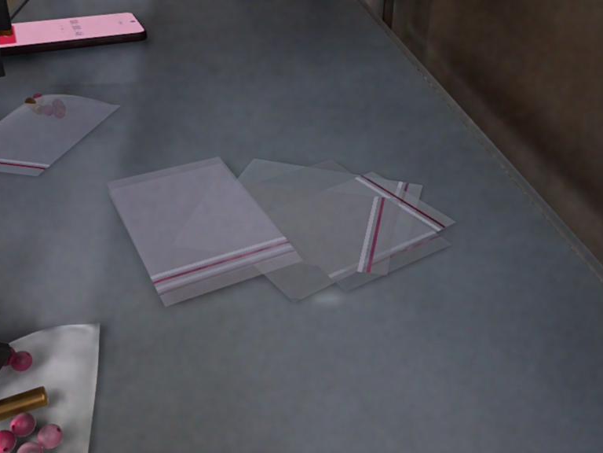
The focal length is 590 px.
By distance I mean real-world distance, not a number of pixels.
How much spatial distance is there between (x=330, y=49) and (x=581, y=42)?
26.4 cm

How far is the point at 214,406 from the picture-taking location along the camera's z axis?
0.218 metres

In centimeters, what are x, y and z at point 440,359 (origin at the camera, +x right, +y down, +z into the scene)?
(5.7, 5.4, 23.7)

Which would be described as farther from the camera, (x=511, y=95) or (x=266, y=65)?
(x=511, y=95)

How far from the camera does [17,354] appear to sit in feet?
0.740

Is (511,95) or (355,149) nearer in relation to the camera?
(355,149)

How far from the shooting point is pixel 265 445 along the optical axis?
0.205 m

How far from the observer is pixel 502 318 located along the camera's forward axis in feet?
0.842

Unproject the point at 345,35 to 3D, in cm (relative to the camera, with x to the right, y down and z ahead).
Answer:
(4.4, -19.3, 59.1)

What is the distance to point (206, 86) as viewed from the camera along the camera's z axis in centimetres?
47.7

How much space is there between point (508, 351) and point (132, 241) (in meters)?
0.189

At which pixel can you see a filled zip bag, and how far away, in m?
(9, 145), 0.386 m

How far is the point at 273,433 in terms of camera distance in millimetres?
209

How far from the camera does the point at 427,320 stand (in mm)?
256

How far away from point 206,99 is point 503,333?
297mm

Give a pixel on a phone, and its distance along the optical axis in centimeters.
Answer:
(98,31), 56.2 centimeters

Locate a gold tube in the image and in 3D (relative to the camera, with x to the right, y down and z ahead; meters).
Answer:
[36, 394], at (-0.094, 0.059, 0.211)

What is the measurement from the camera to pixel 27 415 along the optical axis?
0.668ft

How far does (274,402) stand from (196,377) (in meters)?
0.033

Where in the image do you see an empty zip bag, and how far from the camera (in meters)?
(209, 210), 0.314 meters

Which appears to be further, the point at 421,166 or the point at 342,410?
the point at 421,166
